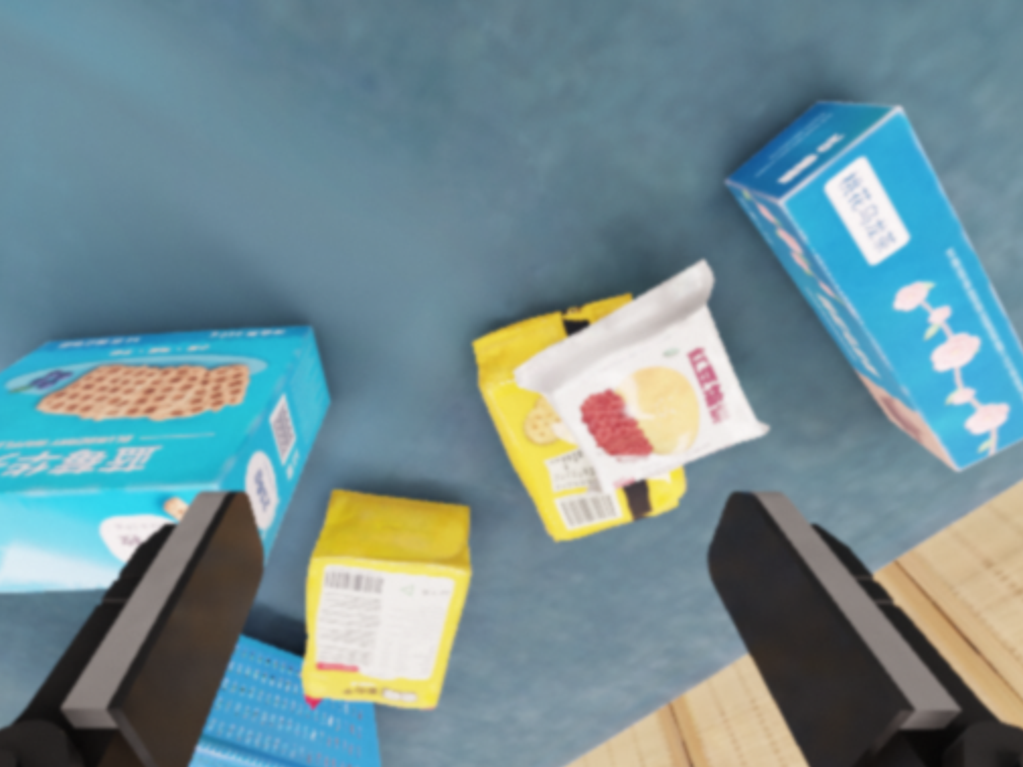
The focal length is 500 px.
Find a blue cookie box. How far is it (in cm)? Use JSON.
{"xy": [138, 421], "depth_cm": 21.6}
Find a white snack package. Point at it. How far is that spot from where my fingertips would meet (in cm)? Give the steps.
Where the fingertips would meet: pixel (486, 506), depth ≈ 9.7 cm
White snack package: pixel (681, 393), depth ≈ 23.0 cm
Ahead = object depth − fingertip depth = 23.0 − 9.7 = 13.3 cm
Right of the fingertips ≈ 9.9 cm
Down from the fingertips ≈ -1.9 cm
Distance = √(ahead² + right² + down²) = √(13.3² + 9.9² + (-1.9)²) = 16.7 cm
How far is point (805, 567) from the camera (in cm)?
7.1
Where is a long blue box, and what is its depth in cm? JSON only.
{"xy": [831, 217], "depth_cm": 21.1}
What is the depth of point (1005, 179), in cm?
25.1
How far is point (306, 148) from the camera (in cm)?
24.5
